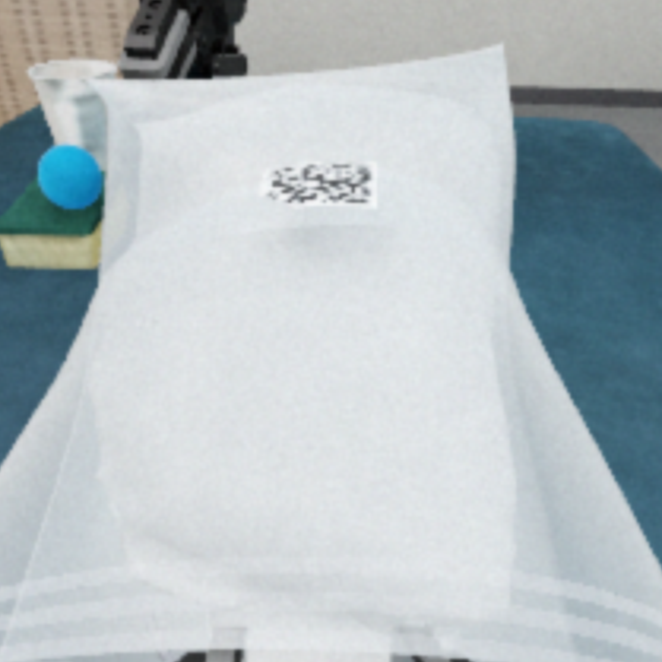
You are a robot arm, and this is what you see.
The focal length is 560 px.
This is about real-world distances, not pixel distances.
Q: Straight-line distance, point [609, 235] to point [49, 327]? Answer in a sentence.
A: They're about 43.1 centimetres apart.
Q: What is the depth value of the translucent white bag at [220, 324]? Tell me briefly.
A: Estimated at 15.1 centimetres.
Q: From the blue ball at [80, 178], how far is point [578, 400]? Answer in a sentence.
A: The distance is about 35.1 centimetres.
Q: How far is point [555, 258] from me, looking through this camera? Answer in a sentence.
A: It's 45.6 centimetres away.
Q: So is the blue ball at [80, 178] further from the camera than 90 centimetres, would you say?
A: no
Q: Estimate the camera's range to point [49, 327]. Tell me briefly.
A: Roughly 33.7 centimetres from the viewpoint.
